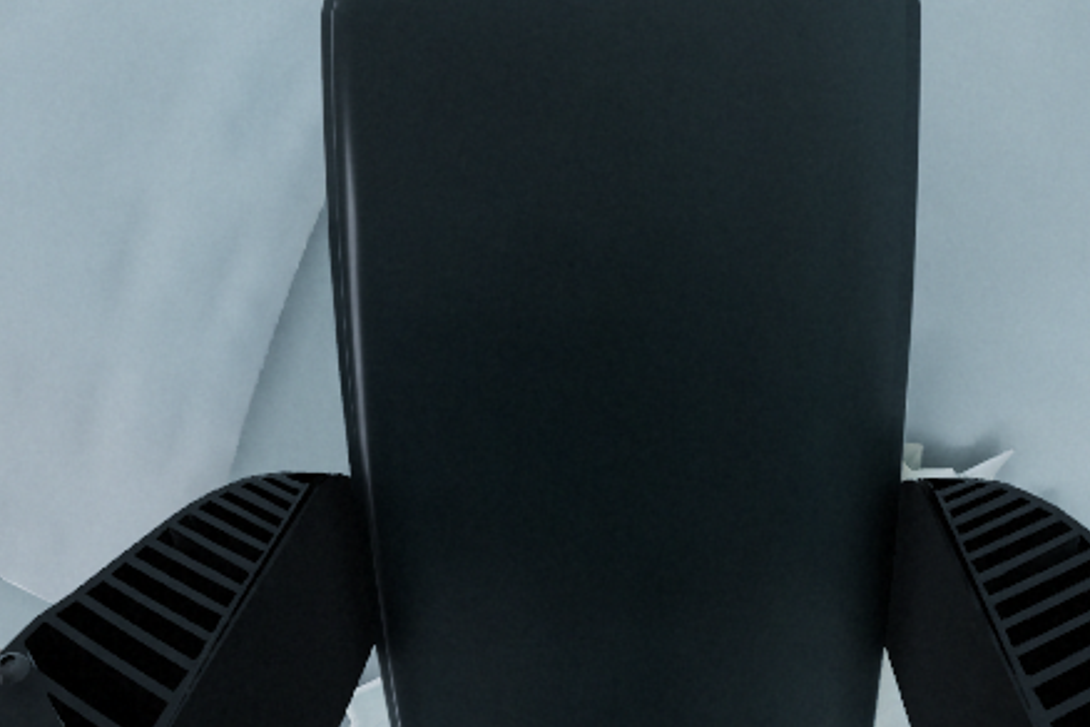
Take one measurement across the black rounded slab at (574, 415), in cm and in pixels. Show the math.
Real span ≈ 6.2 cm
Edge pixels: (343, 415), (905, 415)
Apparent span = 905 - 343 = 562 px
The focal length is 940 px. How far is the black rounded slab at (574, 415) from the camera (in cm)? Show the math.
Depth = focal length · real span / apparent span = 940 · 6.2 / 562 = 10.4 cm
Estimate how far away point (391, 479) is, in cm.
10.1
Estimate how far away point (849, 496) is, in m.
0.102
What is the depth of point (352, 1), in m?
0.088
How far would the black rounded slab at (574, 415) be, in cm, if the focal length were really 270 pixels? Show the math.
Depth = focal length · real span / apparent span = 270 · 6.2 / 562 = 3.0 cm
